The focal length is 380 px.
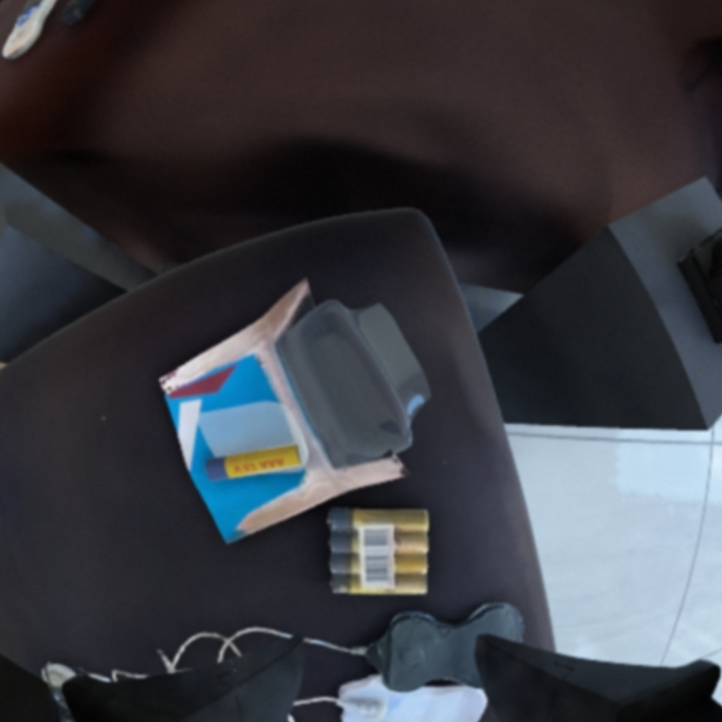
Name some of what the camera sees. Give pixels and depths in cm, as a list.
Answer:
- opened blister packaging [342,414]: 14.1 cm
- battery packaging [232,422]: 16.3 cm

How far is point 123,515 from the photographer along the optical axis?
16.5 centimetres

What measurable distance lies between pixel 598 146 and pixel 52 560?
0.547m

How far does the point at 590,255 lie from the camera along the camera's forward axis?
21.0 centimetres

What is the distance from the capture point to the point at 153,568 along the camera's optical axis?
0.161 metres

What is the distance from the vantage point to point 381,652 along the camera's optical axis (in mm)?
146

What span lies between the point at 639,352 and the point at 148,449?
0.296m

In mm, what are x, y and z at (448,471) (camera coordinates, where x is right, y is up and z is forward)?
(39, -50, 165)

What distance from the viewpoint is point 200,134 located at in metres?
0.299

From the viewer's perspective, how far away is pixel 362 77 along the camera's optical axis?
10.77 inches

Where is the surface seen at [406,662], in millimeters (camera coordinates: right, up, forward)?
(21, -146, 145)

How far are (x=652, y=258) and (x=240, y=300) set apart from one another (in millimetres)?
235

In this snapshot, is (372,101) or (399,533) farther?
(372,101)

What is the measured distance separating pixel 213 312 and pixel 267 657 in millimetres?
151

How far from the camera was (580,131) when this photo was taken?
0.903ft

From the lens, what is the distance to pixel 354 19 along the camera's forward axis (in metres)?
0.273

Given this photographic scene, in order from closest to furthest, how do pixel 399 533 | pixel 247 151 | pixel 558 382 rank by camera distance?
pixel 399 533
pixel 247 151
pixel 558 382

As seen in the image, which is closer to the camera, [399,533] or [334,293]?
[399,533]
